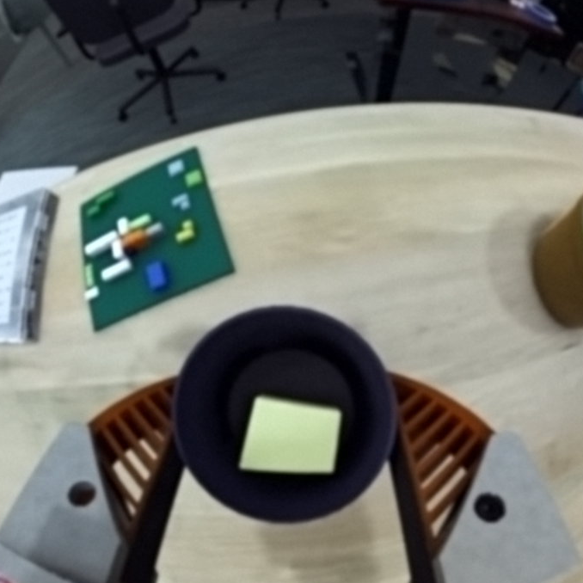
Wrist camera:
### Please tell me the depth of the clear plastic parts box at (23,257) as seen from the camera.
10.8 inches

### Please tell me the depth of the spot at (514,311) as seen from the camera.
9.9 inches

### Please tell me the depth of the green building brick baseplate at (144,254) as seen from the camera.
11.4 inches

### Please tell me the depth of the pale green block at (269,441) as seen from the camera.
3.9 inches

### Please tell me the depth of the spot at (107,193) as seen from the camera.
11.9 inches

